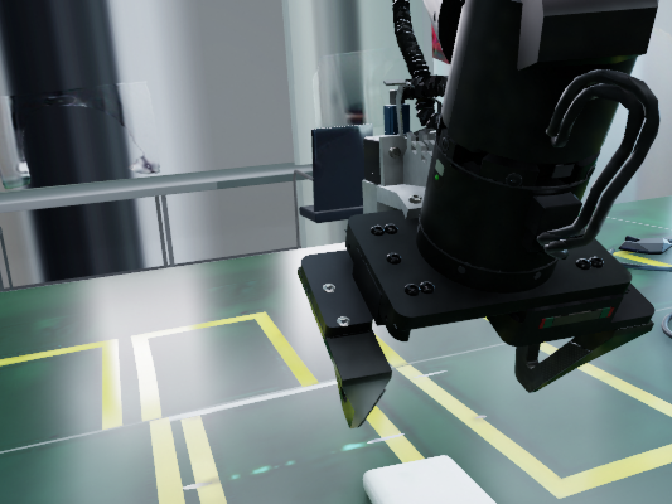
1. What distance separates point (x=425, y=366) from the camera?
~71.2 cm.
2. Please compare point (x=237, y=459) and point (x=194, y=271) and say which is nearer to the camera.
Point (x=237, y=459).
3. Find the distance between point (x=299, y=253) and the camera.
~129.6 cm.
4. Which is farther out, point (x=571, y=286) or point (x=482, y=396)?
Point (x=482, y=396).
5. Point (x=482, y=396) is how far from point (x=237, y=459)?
~25.5 cm.
